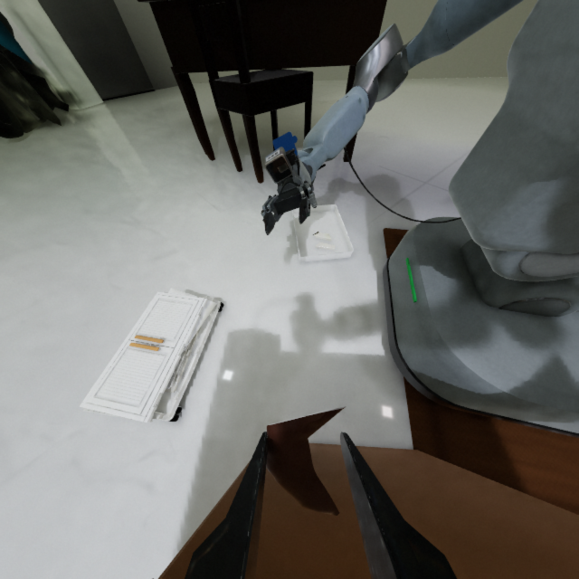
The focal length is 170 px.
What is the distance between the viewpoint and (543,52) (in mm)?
203

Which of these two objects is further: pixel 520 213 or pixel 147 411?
pixel 147 411

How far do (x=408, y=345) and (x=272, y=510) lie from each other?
0.453 meters

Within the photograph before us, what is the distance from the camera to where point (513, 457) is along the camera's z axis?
45.2 centimetres

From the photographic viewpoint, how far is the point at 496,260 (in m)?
0.300

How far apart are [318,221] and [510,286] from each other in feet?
2.685

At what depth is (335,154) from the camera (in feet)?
1.503

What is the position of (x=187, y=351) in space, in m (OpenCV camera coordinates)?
(-0.333, 0.203, 0.566)

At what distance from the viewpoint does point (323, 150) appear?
0.441 metres

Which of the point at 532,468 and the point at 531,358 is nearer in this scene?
the point at 531,358

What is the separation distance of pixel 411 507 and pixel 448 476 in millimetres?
176

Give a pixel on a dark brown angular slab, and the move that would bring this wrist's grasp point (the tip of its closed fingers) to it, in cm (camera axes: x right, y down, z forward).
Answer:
(284, 434), offset (-0.8, -0.6, -0.7)

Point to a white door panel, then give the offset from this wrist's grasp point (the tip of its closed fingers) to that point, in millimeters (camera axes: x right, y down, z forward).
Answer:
(177, 315), offset (-388, 27, 517)

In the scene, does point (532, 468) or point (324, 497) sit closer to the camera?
point (324, 497)

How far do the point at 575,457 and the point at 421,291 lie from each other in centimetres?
58.3

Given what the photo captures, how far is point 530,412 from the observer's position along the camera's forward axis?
13.02 inches

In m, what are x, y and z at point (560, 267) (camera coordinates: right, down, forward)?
(0.431, -0.035, 0.275)

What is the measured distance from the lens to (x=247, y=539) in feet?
0.130

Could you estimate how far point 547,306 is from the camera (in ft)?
1.140

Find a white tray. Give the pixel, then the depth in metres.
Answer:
[305, 232], 0.960 metres
